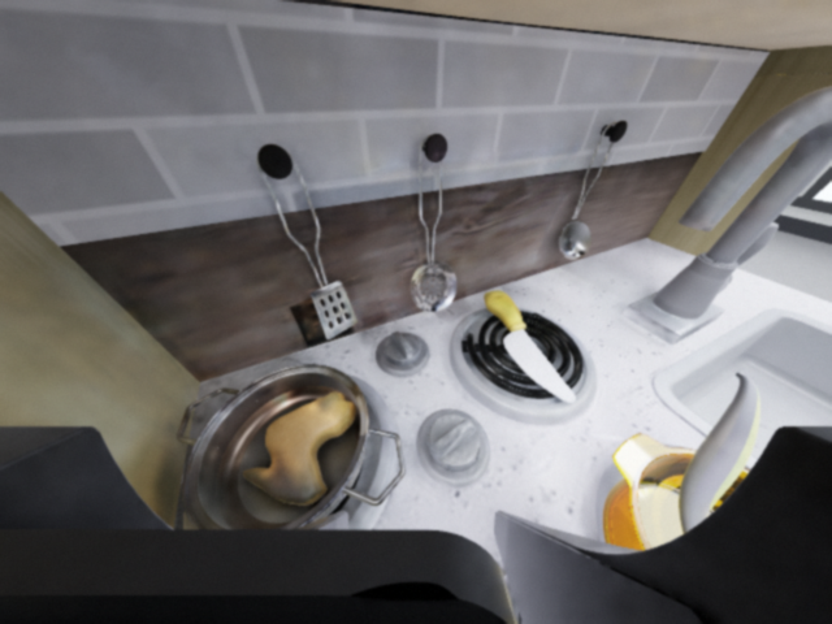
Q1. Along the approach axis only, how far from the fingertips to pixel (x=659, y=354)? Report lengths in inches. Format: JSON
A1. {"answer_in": 5.7}

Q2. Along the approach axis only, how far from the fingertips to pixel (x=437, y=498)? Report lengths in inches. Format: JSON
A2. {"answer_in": 1.8}

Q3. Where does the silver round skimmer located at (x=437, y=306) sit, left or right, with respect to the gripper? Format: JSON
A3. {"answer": "right"}

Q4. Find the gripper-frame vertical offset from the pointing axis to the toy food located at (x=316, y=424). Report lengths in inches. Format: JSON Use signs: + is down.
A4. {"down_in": -0.5}

